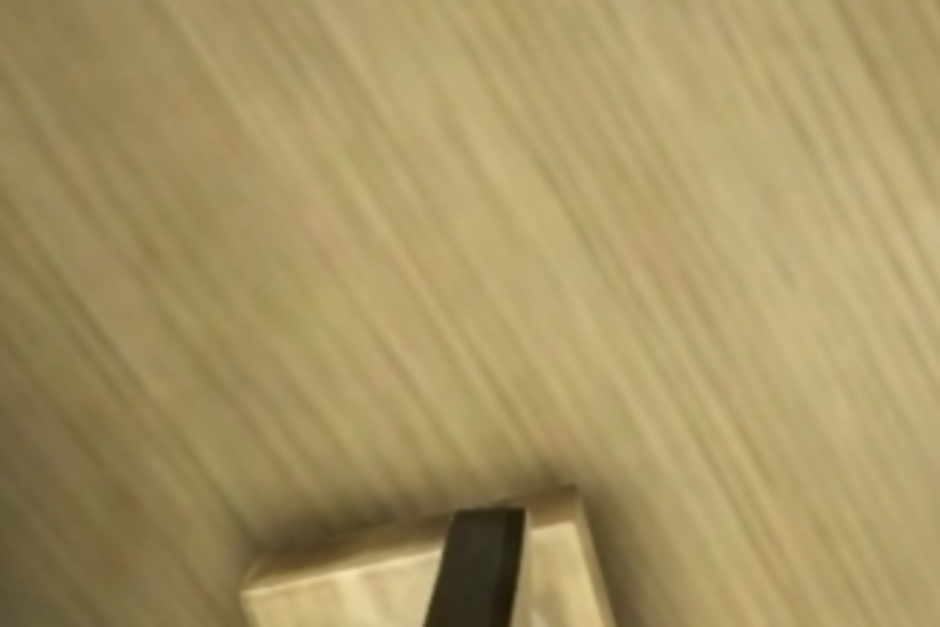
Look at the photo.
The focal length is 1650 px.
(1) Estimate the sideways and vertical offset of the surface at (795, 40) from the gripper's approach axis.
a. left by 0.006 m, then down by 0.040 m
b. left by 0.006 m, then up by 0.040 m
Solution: b
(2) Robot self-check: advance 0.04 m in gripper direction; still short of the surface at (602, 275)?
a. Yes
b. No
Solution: a
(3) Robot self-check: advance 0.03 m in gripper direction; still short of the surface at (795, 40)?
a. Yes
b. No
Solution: a
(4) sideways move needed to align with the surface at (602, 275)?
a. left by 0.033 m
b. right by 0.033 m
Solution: a
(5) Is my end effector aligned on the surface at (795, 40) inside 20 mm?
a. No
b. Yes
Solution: a
